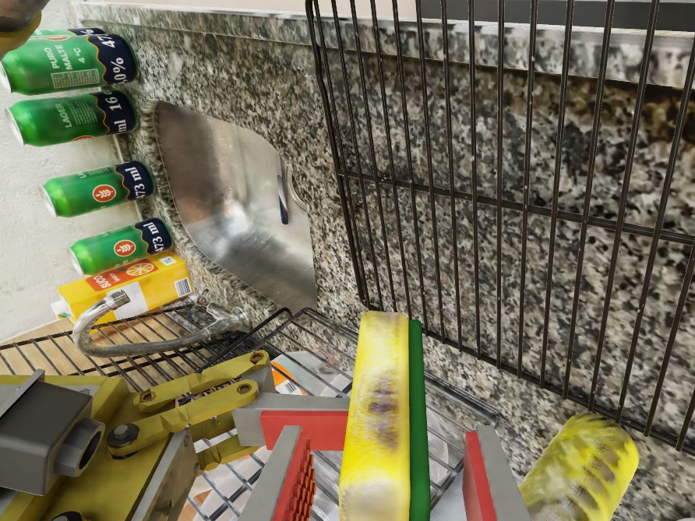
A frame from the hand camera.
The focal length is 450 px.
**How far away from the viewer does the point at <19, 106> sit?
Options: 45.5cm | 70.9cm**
70.9cm

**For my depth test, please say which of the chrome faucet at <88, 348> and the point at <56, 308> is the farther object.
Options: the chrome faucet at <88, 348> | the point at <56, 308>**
the point at <56, 308>

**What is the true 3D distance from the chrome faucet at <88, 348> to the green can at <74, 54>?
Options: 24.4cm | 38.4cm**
38.4cm

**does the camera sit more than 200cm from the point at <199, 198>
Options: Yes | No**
No

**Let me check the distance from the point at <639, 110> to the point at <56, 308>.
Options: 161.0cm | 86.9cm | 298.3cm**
86.9cm

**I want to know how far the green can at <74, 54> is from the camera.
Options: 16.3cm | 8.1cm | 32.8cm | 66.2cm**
66.2cm

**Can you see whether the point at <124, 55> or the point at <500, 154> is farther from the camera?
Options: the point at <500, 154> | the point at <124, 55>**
the point at <124, 55>

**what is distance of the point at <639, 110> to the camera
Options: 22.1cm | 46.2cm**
22.1cm

